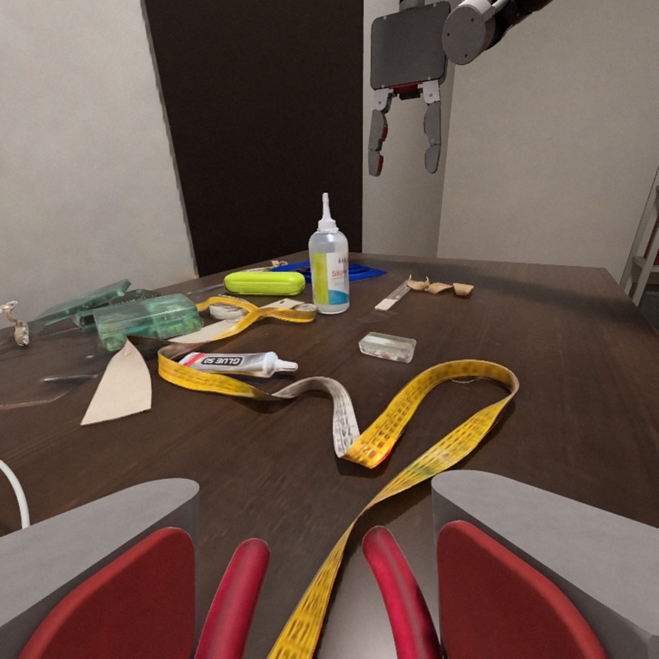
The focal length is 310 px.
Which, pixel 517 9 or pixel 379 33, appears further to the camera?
pixel 379 33

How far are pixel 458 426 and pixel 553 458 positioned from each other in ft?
0.20

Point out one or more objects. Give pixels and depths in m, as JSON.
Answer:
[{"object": "glue bottle", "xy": [334, 285], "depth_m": 0.462}, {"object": "beige strip", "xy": [128, 373], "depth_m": 0.317}, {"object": "red handled pliers", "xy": [377, 552], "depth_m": 0.080}, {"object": "translucent green box", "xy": [166, 308], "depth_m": 0.416}, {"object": "yellow tape measure", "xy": [457, 444], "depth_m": 0.213}, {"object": "silver glue tube", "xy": [261, 362], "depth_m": 0.300}]

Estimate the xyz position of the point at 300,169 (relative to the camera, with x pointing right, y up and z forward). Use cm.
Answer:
(-9.5, 53.0, 102.6)

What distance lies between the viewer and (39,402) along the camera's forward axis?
0.933ft

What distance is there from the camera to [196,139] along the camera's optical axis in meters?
0.71

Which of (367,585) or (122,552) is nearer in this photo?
(122,552)

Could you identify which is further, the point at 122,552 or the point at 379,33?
the point at 379,33

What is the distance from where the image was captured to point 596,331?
1.267 ft

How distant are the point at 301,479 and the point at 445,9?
30.65 inches

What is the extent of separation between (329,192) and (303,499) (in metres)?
1.18

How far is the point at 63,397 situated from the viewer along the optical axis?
0.29 meters

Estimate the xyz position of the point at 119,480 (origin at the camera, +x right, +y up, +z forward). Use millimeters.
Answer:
(-135, -98, 200)

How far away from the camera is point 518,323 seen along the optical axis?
42.1 centimetres

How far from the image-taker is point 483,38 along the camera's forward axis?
1.542 ft

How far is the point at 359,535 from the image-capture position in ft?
0.53

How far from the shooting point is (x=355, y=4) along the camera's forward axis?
111.3cm

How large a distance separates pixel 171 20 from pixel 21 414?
30.85 inches
